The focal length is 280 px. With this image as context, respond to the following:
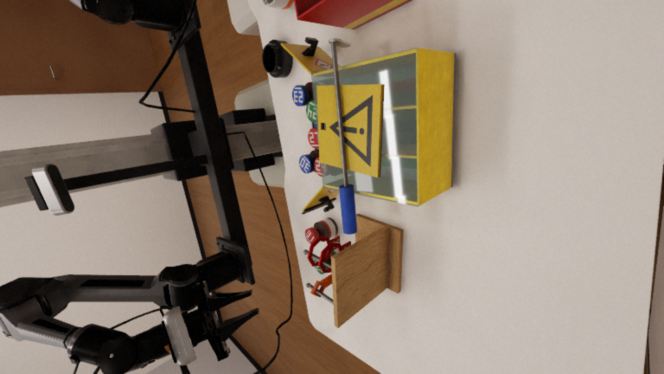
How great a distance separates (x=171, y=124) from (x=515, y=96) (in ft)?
2.721

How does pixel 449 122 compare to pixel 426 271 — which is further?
pixel 426 271

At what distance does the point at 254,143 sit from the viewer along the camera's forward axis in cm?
101.3

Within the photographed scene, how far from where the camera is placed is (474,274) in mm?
382

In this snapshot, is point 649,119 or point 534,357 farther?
point 534,357

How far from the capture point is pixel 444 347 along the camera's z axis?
1.475 feet

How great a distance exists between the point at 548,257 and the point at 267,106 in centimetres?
115.0

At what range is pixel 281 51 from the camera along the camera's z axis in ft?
1.730

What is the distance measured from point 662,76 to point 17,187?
1059 millimetres

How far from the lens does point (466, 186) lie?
0.359 meters

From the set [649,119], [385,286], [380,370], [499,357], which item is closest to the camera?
[649,119]

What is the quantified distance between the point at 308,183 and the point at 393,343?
359 millimetres

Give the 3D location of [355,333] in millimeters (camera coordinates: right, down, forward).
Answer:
(53, 325, 619)

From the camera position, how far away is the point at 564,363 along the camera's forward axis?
0.328 metres

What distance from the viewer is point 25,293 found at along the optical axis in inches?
20.45

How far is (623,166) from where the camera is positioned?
0.827 ft

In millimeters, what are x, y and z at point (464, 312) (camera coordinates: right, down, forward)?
(194, 182, 407)
